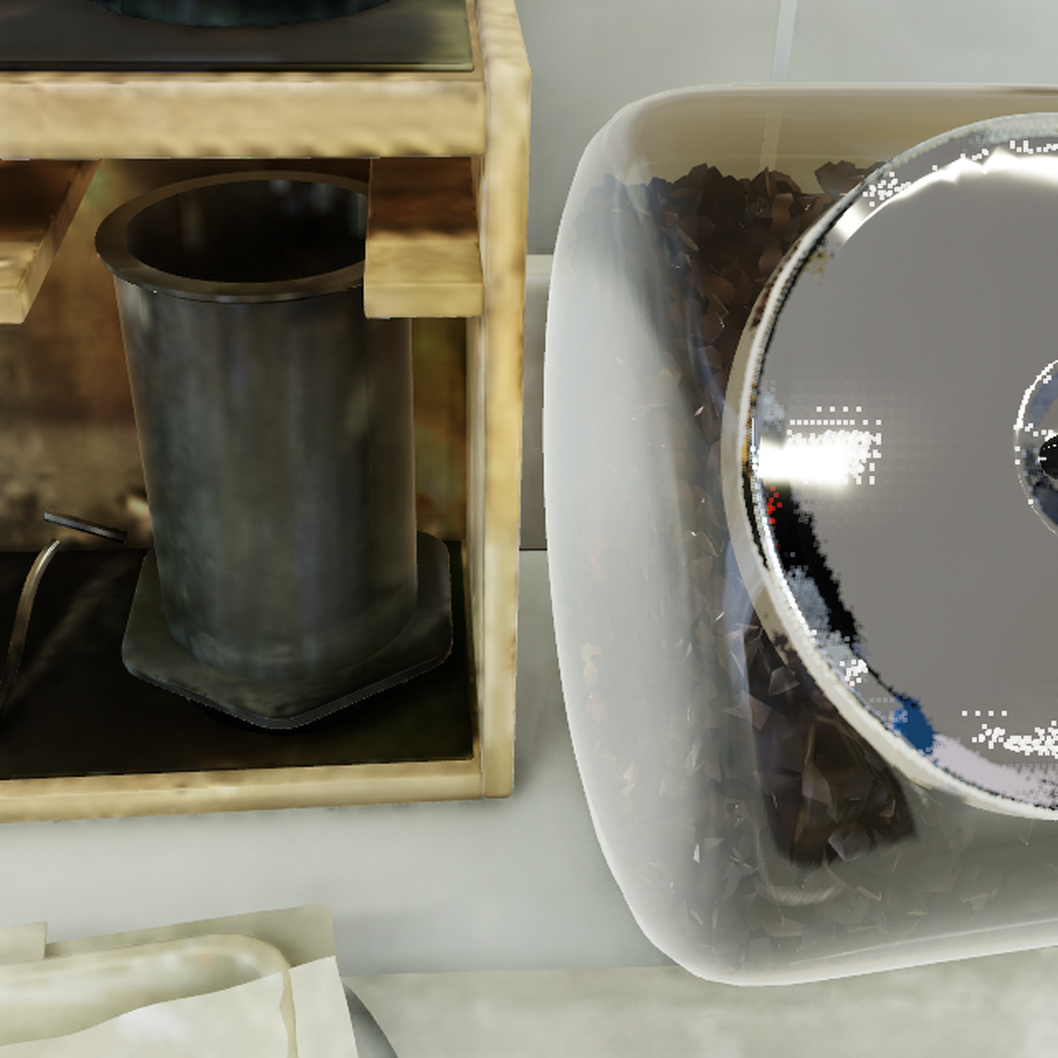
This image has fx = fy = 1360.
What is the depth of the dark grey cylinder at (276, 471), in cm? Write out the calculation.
Physical size ~ 14.6 cm
Edges: (256, 172), (294, 733)
Size in the image = sqrt((294 - 256)**2 + (733 - 172)**2) = 562 px
Depth = focal length * physical size / size in the image = 1360 * 14.6 / 562 = 35.3 cm
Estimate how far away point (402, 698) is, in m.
0.388
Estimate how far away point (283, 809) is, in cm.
36.8
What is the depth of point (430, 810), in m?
0.371
